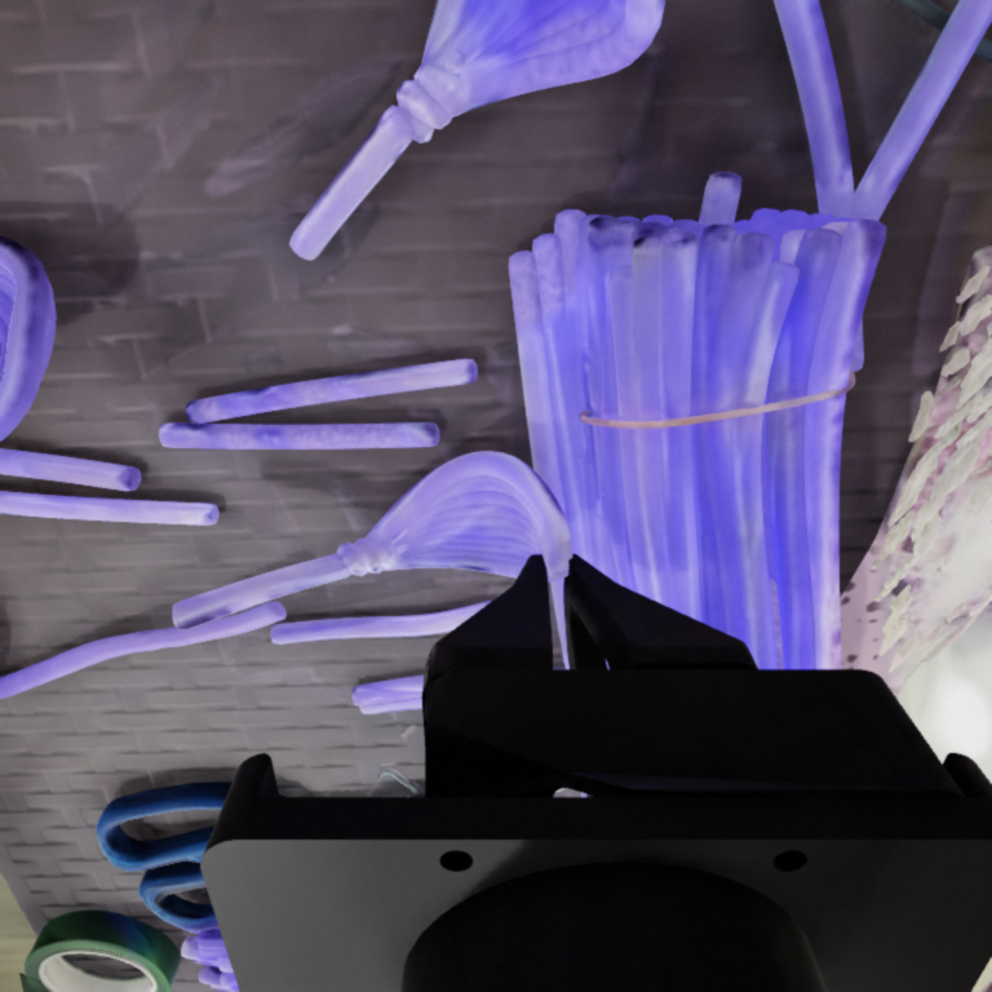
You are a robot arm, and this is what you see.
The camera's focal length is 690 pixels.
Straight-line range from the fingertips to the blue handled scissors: 0.194 m.
